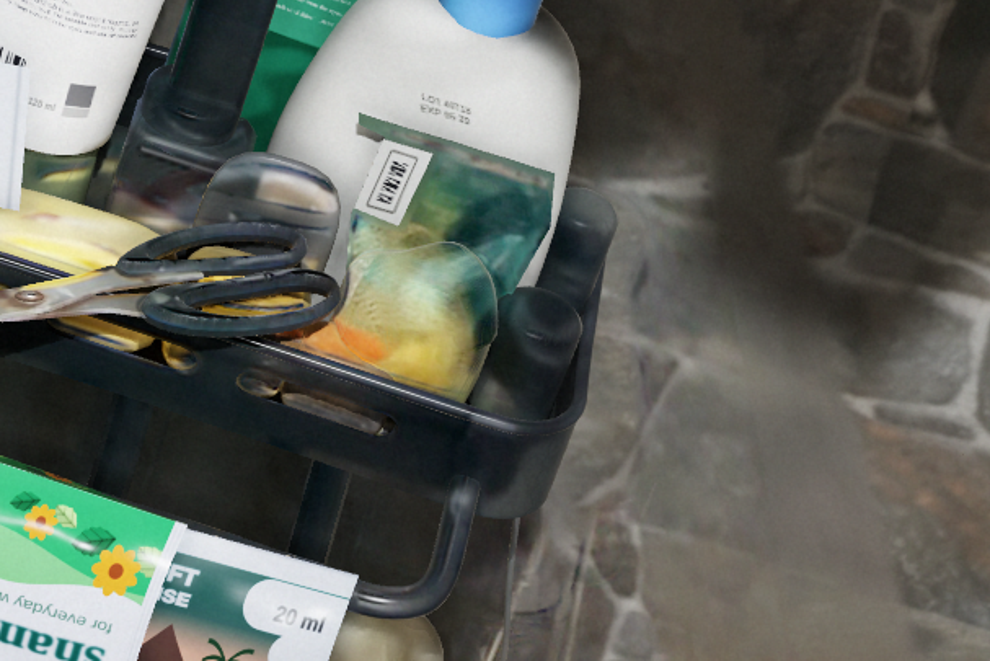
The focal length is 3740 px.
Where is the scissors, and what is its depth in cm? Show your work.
Position in the image: (48, 302)
Opposite edges: (54, 279), (335, 279)
Span in pixels = 335 - 54 = 281 px
True span ~ 8.8 cm
Distance from the camera = focal length * true span / span in pixels = 3740 * 8.8 / 281 = 117.1 cm
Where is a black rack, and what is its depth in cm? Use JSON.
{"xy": [441, 448], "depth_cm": 117.8}
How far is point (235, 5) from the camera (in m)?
1.195
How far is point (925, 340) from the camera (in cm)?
132.4
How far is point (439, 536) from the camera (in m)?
1.175
